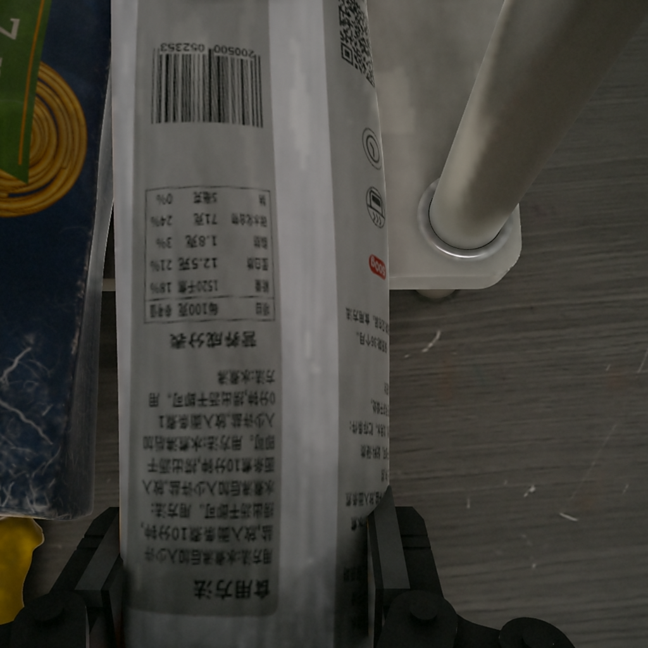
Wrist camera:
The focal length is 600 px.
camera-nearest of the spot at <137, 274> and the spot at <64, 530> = spot at <137, 274>
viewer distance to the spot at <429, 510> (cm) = 24.6
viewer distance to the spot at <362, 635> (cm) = 13.0
